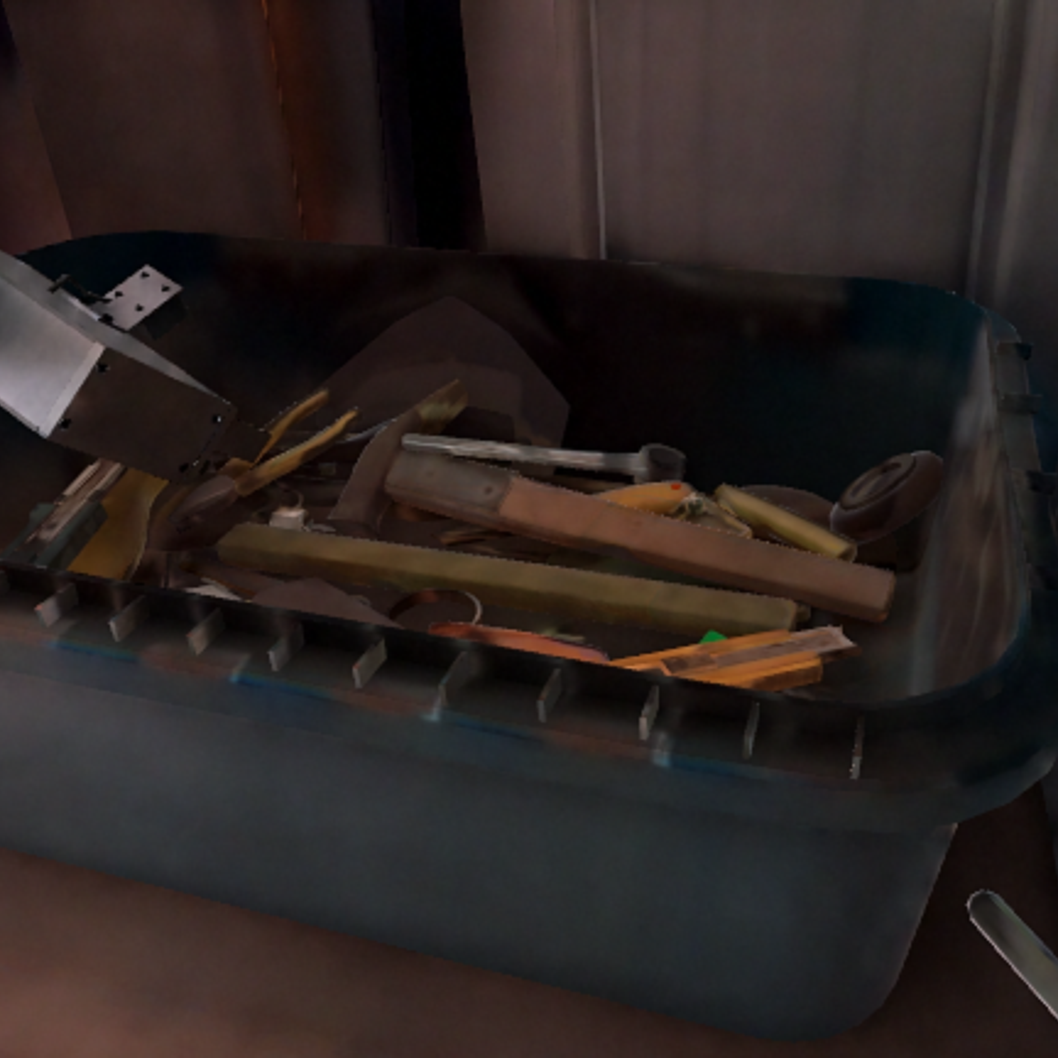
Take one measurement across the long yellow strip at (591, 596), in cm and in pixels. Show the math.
Actual size ≈ 31.4 cm
Opposite edges: (218, 543), (795, 625)
Size in pixels = √((795 − 218)² + (625 − 543)²) = 583 px
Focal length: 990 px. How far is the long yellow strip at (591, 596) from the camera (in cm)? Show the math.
Distance = focal length × actual size ÷ size in pixels = 990 × 31.4 ÷ 583 = 53.3 cm
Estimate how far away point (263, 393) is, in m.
0.690
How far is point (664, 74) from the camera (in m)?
0.564
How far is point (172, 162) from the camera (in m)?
0.676
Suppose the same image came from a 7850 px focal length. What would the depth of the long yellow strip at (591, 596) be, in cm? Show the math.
Distance = focal length × actual size ÷ size in pixels = 7850 × 31.4 ÷ 583 = 422.8 cm
